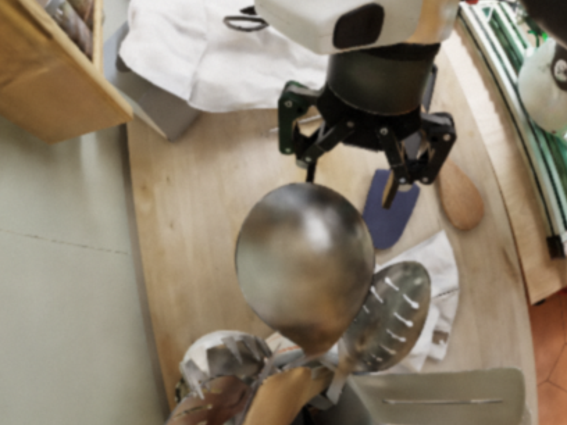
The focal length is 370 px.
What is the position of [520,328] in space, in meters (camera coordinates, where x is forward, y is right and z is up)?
(0.454, 0.350, -0.179)

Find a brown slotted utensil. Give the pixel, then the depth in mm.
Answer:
[236,389], 269 mm

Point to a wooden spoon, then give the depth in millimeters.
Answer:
[457,202], 473 millimeters

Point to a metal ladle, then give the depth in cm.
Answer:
[317,268], 20.3 cm

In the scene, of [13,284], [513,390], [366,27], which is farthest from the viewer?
[13,284]

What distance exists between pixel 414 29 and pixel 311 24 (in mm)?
64

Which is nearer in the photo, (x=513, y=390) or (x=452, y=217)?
(x=513, y=390)

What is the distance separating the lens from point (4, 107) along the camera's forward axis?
0.747ft

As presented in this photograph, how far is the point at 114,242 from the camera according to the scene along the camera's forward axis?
440mm

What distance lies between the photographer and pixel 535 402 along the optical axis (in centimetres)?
43.2

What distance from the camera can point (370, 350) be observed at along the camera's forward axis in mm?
232

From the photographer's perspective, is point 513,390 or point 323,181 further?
point 323,181

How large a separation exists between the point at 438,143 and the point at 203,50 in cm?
28.9

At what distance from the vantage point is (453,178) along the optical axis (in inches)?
18.78

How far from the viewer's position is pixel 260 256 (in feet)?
0.680

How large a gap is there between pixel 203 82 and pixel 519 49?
1.853 ft

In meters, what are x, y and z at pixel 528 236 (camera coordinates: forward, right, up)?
(0.525, 0.409, -0.053)

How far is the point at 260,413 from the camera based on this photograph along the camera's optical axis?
0.635ft

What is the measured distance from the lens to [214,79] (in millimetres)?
406

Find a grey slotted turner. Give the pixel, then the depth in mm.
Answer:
[500,417], 200 mm

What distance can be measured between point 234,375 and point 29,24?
0.889 ft
